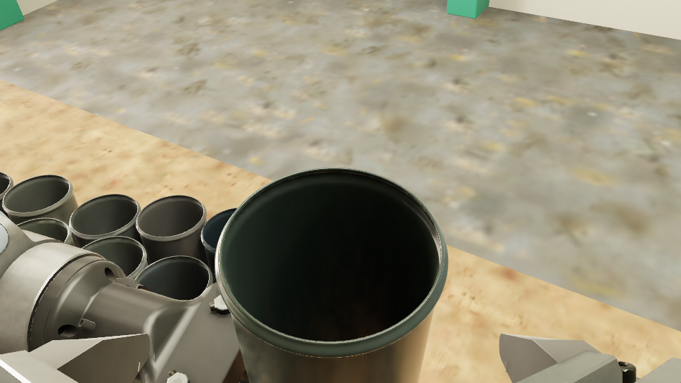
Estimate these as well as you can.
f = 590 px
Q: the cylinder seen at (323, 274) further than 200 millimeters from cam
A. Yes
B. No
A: A.
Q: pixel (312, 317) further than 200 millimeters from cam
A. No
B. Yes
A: B.
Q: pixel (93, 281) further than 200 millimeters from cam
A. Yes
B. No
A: A.
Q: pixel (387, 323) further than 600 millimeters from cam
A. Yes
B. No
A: B.
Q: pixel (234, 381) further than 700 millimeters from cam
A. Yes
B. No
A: B.
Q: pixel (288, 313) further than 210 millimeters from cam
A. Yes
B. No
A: A.
